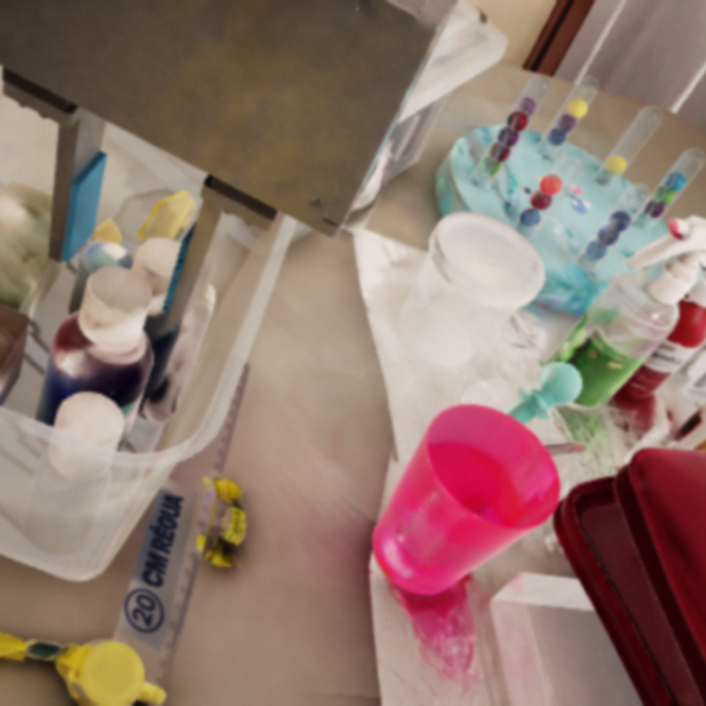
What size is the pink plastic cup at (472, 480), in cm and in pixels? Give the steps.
Actual span ≈ 9.7 cm
Edges: (372, 548), (536, 437)
Span in pixels = √((536 − 372)² + (548 − 437)²) = 198 px
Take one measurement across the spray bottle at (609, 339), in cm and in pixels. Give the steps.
Actual span ≈ 4.4 cm
Edges: (582, 317), (640, 366)
Span in pixels = √((640 − 582)² + (366 − 317)²) = 76 px
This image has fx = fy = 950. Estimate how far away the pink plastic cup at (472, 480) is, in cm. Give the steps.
Depth = focal length × actual span ÷ span in pixels = 950 × 9.7 ÷ 198 = 46.5 cm
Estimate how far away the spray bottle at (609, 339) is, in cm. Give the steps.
Depth = focal length × actual span ÷ span in pixels = 950 × 4.4 ÷ 76 = 55.0 cm
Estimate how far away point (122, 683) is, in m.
0.387
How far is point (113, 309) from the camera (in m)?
0.386
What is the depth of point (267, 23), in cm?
25.6
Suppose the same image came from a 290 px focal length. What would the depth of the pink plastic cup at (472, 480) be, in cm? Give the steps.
Depth = focal length × actual span ÷ span in pixels = 290 × 9.7 ÷ 198 = 14.2 cm
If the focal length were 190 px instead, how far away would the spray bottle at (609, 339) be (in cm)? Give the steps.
Depth = focal length × actual span ÷ span in pixels = 190 × 4.4 ÷ 76 = 11.0 cm
